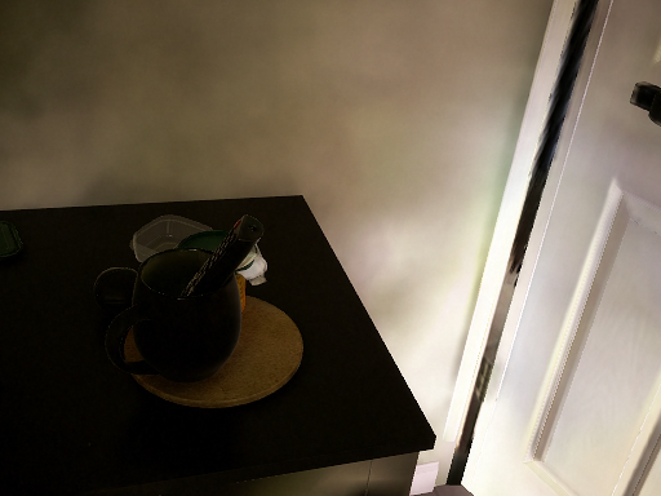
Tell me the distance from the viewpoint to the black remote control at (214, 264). 653 millimeters or so.
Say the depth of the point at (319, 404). Its depth is about 713 millimeters.
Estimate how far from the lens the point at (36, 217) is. Maybe 962 millimeters.
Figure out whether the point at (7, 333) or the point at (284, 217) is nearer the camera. The point at (7, 333) is the nearer one.
